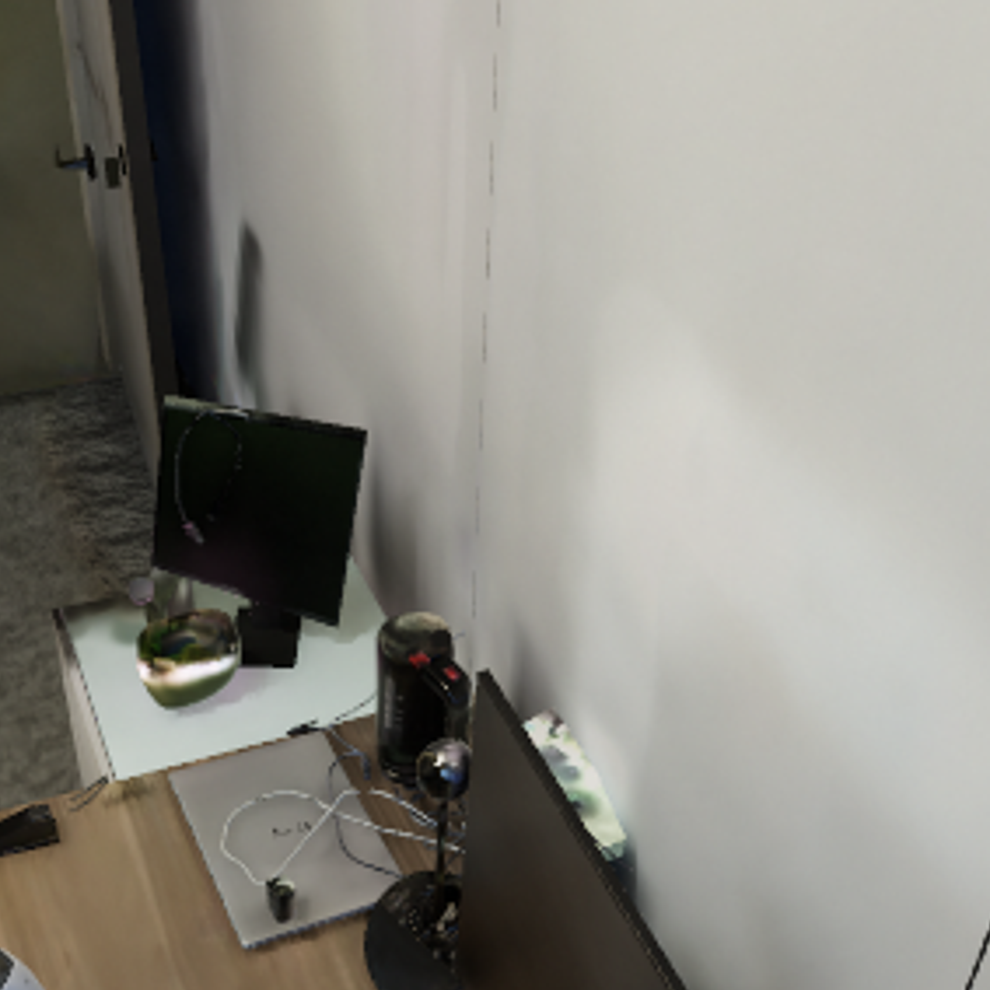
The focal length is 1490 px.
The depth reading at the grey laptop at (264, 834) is 1.8 metres.
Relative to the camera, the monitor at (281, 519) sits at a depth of 2.3 metres.
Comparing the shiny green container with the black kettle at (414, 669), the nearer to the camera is the black kettle.
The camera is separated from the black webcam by 1.7 metres.
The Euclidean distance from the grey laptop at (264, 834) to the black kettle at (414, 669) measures 0.3 metres.
